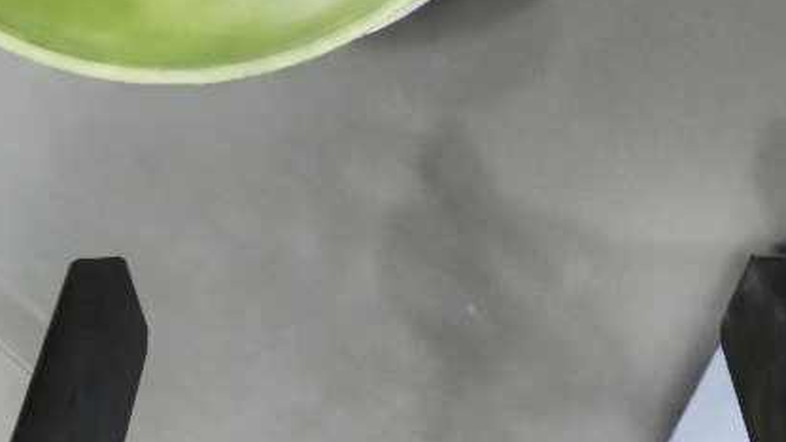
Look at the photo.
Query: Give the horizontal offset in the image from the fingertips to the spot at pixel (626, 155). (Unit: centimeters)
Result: Right by 5.7cm.
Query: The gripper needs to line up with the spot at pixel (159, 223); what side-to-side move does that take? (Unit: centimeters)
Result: Left by 7.7cm.
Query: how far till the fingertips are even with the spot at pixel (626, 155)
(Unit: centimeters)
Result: About 8.8cm.
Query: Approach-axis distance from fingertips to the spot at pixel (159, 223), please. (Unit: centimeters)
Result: About 8.1cm.
